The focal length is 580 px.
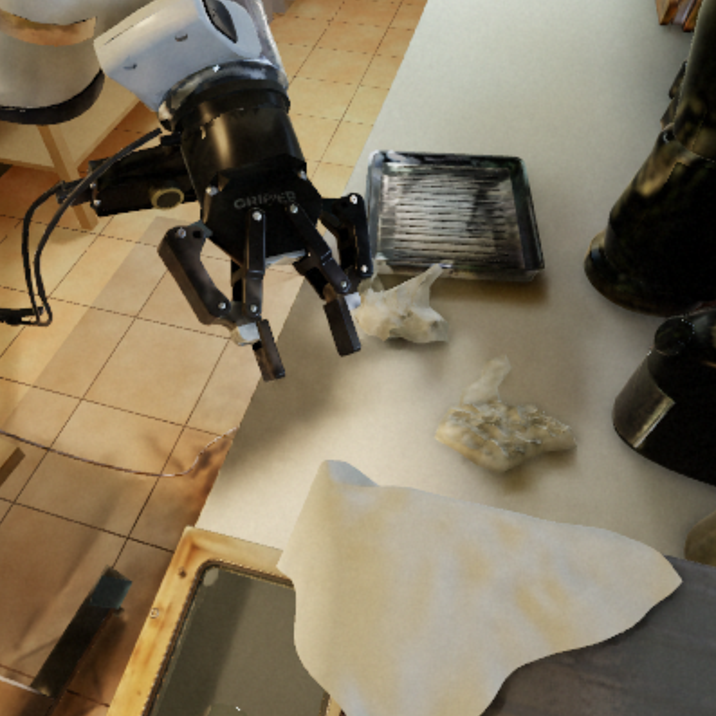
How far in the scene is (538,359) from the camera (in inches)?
29.98

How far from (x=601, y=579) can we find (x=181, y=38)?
371 mm

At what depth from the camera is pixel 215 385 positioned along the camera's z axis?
1.834 meters

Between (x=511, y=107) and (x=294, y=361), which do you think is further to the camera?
(x=511, y=107)

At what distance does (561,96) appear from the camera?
1165 millimetres

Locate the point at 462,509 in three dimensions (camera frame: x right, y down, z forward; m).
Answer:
(0.064, 0.093, 0.361)

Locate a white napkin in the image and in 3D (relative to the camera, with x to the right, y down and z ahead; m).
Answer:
(413, 666), at (0.028, 0.160, 0.306)

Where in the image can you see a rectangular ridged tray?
(484, 211)

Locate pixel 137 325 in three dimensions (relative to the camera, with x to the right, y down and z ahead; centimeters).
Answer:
(-77.0, -11.4, 197.2)

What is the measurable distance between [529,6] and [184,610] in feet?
5.050

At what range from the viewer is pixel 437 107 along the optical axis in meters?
1.132

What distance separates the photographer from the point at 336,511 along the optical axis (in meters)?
0.366

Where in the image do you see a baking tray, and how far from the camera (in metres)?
(504,275), 0.834 metres

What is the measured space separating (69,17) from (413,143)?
32.09 inches

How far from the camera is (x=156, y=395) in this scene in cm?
180.1

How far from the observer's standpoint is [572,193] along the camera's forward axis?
974 millimetres

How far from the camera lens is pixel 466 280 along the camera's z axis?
845 millimetres

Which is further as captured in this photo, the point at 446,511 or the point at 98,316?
the point at 98,316

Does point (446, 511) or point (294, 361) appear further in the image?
point (294, 361)

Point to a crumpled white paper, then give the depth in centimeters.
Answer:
(403, 312), 77.2 centimeters

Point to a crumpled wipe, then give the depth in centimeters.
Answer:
(513, 428), 68.1 centimeters

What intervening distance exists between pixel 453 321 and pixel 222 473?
0.367 m
